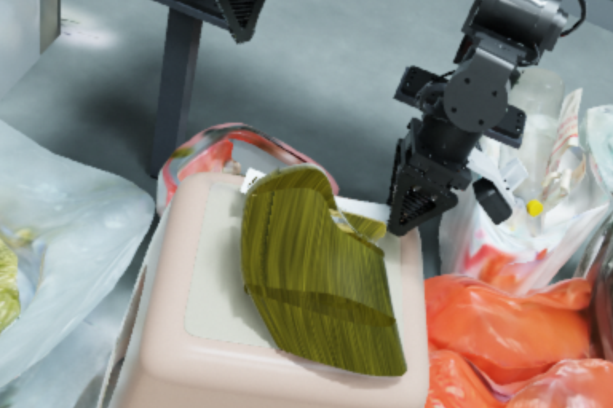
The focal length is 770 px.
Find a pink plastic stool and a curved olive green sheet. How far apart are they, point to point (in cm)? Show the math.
Pink plastic stool: at (205, 375), depth ≈ 69.7 cm
Curved olive green sheet: at (310, 303), depth ≈ 73.2 cm
Gap in the image plane ≈ 10.9 cm
Depth gap = 73.2 - 69.7 = 3.5 cm
Straight-line distance = √(gap in the image plane² + depth gap²) = √(10.9² + 3.5²) = 11.4 cm
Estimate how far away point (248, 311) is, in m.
0.738
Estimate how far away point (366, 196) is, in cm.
160.3
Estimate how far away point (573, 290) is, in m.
1.321
